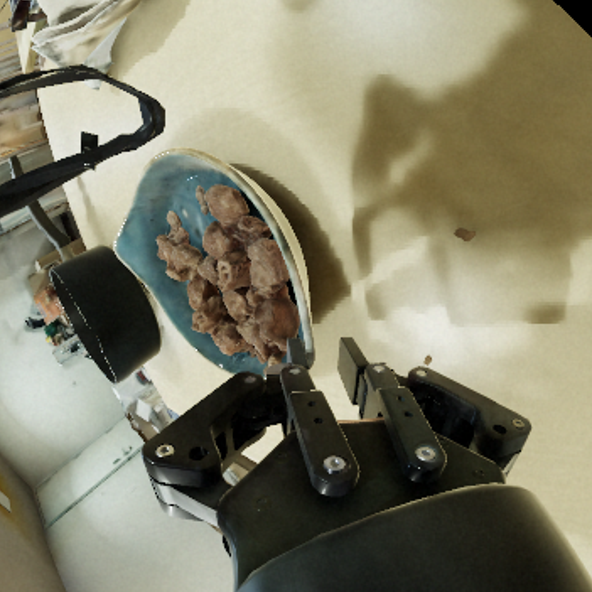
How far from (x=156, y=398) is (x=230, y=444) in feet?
5.832

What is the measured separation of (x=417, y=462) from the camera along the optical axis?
0.064 metres

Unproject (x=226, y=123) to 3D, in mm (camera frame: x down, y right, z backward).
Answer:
(-113, -41, -172)

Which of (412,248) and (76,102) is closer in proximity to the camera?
(412,248)

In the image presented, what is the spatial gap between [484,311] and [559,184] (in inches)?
2.85

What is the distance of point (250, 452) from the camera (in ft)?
1.375

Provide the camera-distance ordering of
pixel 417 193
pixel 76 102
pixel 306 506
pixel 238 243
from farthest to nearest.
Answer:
pixel 76 102 → pixel 238 243 → pixel 417 193 → pixel 306 506

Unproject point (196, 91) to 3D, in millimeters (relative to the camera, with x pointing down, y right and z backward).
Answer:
(-144, -64, -170)

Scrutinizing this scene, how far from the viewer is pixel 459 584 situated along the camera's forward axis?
0.020 metres

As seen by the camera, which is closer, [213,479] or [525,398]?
[213,479]

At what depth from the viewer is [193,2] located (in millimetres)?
130

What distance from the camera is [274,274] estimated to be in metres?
0.168

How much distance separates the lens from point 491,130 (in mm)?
96

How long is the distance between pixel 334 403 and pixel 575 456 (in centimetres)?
19.3

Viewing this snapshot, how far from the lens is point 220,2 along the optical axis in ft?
0.404

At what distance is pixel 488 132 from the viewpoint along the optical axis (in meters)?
0.097

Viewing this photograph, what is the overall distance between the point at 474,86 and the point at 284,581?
16.1 cm
